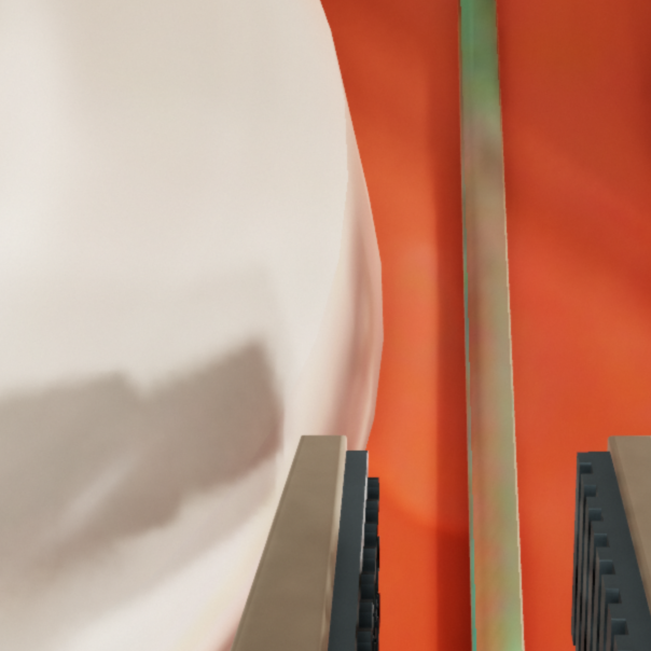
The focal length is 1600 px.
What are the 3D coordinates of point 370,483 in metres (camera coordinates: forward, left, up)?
(0.146, -0.004, -0.014)

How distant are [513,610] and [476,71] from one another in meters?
0.090

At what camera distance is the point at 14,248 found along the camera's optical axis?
0.175 m

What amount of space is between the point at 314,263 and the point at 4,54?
44mm

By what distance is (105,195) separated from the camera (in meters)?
0.179

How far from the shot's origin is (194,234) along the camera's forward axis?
0.178m

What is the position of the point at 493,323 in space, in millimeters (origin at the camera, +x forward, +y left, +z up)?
(228, -24, 0)

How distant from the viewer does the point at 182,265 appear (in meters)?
0.176

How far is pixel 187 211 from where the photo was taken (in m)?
0.179

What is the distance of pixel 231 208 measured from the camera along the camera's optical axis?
181 mm

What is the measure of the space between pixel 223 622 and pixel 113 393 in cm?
3.7

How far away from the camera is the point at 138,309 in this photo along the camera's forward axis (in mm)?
173

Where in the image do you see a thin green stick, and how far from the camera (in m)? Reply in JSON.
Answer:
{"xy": [486, 341], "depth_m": 0.226}

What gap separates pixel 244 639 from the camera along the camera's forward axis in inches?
4.67
